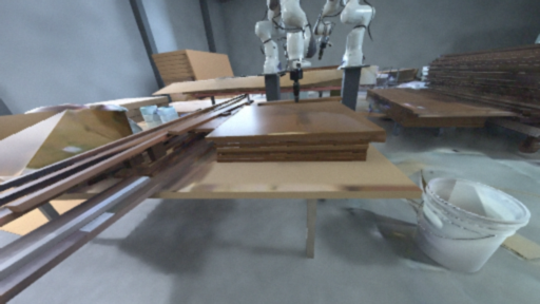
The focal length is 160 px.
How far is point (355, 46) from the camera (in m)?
1.240
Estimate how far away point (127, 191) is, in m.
0.529
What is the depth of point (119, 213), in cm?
46.4
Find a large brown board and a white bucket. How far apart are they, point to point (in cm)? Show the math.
Large brown board: pixel (315, 124), depth ≈ 75.4 cm
White bucket: pixel (461, 224), depth ≈ 73.3 cm
Difference across the image ≈ 78.2 cm
Depth difference = 75.4 − 73.3 = 2.1 cm
Total distance = √(difference across the image² + depth difference²) = √(78.2² + 2.1²) = 78.2 cm
